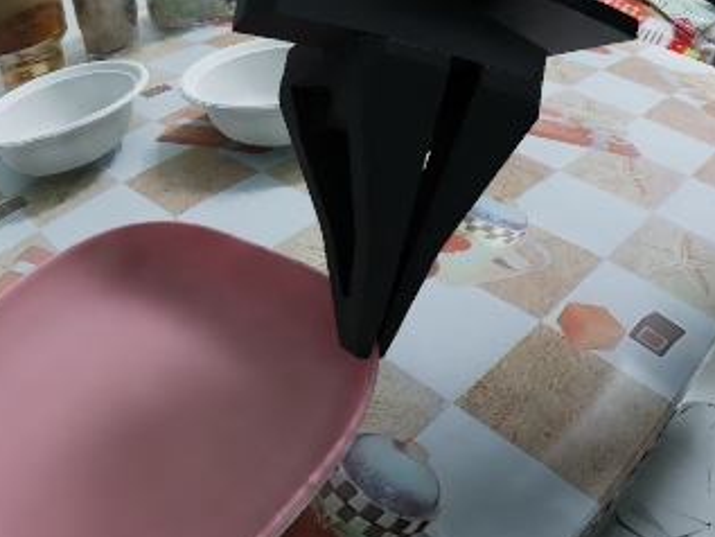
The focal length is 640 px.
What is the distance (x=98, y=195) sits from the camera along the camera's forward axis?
393 millimetres

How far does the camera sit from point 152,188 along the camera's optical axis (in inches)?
15.48

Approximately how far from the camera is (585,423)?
0.238 m

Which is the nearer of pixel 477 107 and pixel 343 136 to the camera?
pixel 477 107

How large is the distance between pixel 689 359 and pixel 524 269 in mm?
93

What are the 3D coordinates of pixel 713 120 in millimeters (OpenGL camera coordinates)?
(287, 131, -462)

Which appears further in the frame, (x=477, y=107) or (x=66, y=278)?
(x=66, y=278)

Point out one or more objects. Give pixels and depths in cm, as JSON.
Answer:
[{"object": "pink square plate", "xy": [156, 382], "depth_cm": 19.4}]

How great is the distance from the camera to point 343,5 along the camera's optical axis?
0.411 feet

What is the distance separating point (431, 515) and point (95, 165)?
0.342m

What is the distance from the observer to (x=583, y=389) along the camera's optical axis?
252mm

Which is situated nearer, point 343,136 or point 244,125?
point 343,136

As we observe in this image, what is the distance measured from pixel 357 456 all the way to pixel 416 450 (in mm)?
22

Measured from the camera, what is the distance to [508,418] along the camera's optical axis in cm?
24.2

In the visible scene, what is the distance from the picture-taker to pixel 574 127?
0.442m

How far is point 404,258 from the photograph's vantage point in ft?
0.510

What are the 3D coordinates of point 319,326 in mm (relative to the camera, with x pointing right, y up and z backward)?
(-11, -17, -191)
